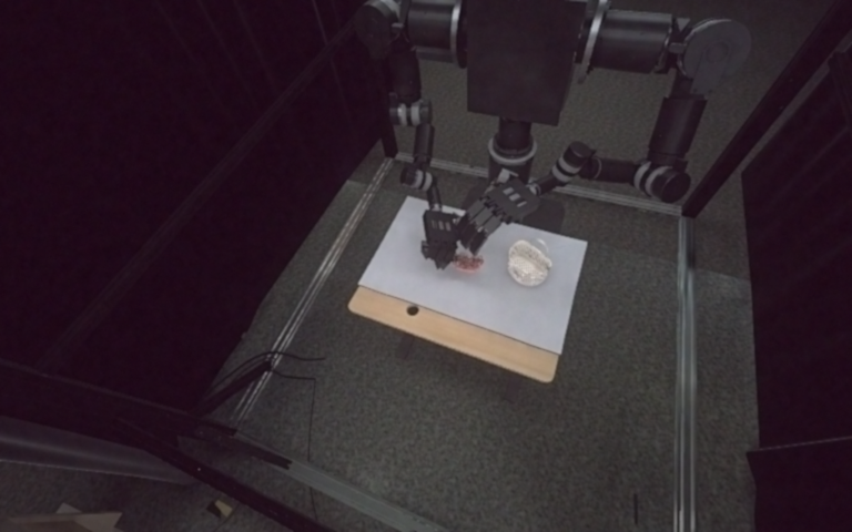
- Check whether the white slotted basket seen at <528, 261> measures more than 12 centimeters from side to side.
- yes
